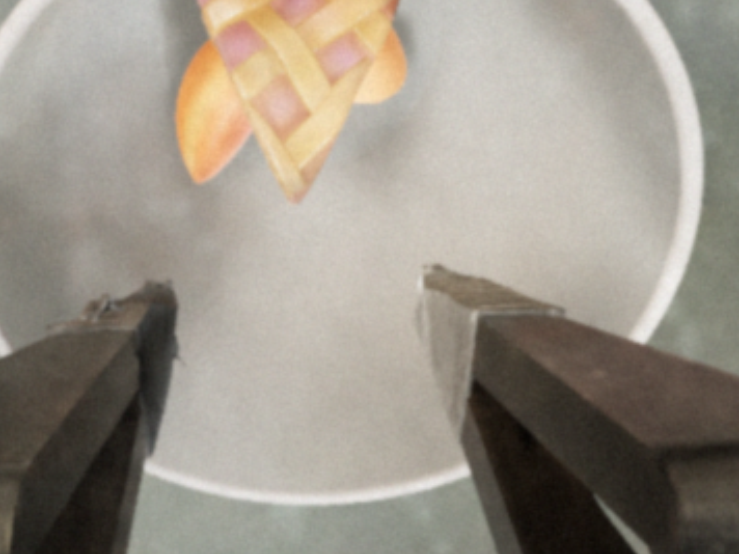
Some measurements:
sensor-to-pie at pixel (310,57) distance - 199 millimetres
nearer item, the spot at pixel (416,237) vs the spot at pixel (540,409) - The spot at pixel (540,409)
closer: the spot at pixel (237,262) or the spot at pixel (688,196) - The spot at pixel (688,196)
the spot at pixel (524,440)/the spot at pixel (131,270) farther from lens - The spot at pixel (131,270)
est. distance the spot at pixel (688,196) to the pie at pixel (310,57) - 87 millimetres
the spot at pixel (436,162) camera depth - 243 millimetres
